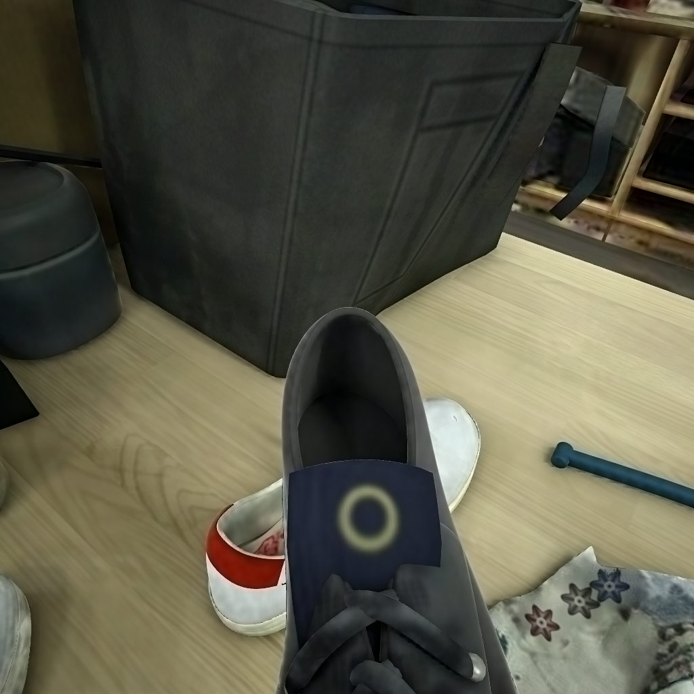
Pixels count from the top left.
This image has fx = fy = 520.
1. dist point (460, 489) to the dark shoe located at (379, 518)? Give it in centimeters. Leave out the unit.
28
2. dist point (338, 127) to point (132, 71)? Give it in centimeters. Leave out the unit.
21
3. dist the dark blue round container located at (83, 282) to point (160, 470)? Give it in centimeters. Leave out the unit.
20
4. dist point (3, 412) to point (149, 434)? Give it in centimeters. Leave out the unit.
12
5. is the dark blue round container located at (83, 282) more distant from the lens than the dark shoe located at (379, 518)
Yep
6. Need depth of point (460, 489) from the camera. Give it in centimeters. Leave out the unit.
39
